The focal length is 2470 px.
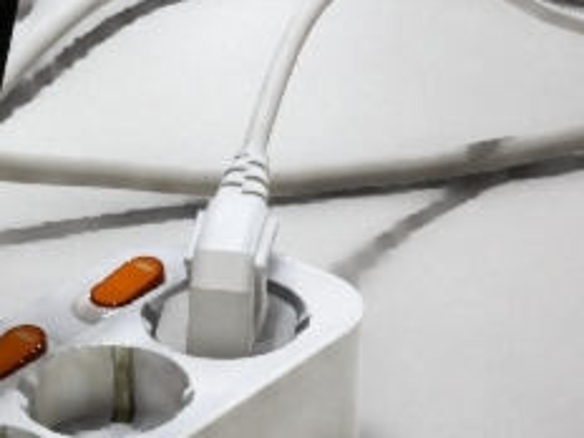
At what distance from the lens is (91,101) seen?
776 mm

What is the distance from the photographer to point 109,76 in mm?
793

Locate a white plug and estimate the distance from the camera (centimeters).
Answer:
(225, 280), 56.7 centimeters

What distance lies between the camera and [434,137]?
0.754 metres

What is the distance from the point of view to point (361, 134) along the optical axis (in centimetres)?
75.6

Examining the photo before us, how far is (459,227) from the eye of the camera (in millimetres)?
705

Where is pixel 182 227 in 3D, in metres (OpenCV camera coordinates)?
(-0.031, 0.003, 0.704)

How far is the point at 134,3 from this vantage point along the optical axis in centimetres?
84.4

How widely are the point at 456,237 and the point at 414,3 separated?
16.3 centimetres

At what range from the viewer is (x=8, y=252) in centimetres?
69.2

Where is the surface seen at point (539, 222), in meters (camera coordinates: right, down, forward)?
(0.070, 0.001, 0.707)

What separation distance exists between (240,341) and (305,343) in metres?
0.015

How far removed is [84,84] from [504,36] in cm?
14.1

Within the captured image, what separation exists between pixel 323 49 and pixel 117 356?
26.2cm

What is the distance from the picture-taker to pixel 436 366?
640mm
